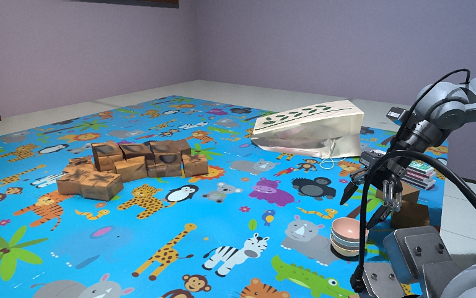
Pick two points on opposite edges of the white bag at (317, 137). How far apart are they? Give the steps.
Real span ≈ 41.6 cm
Edge pixels: (259, 147), (360, 130)
Apparent span = √((360 - 259)² + (147 - 130)²) = 102 px
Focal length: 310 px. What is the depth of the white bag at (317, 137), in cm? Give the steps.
Depth = focal length × real span / apparent span = 310 × 41.6 / 102 = 126.4 cm
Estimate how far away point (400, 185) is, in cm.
63.5
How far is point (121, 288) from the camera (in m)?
0.618
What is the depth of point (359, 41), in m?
2.171
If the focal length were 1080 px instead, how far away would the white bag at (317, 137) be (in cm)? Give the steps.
Depth = focal length × real span / apparent span = 1080 × 41.6 / 102 = 440.5 cm
